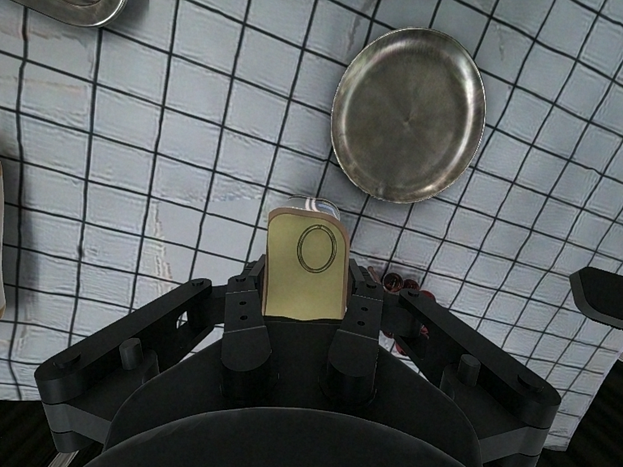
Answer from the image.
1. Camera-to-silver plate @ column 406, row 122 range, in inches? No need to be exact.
8 in
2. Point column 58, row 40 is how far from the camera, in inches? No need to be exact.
7 in
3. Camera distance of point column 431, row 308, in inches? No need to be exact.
4 in
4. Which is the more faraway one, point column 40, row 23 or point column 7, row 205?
point column 7, row 205
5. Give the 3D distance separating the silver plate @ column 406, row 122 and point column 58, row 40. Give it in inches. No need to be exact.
11 in
